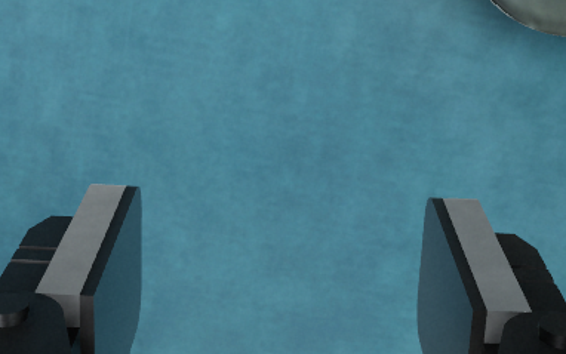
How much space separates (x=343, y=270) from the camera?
318mm

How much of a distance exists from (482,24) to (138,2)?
91 mm

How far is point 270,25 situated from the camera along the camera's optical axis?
29.3cm

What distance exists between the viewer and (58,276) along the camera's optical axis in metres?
0.13

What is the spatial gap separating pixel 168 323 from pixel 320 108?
0.257 ft

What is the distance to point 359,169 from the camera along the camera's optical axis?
0.31 m

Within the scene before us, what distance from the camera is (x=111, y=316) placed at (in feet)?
0.45

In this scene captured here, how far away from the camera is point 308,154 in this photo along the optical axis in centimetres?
30.5

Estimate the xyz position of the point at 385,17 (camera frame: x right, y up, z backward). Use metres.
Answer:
(0.027, 0.042, -0.292)

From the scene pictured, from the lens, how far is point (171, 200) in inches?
12.21

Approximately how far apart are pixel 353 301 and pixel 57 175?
0.09 metres

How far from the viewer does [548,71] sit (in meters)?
0.30

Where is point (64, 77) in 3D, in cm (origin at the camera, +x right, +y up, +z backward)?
(-5.9, 2.7, -29.8)

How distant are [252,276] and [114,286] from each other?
0.593 feet

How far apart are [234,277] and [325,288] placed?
1.02 inches

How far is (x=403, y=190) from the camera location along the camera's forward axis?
0.31 meters

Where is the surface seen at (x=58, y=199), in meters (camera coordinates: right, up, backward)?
(-0.063, -0.006, -0.310)
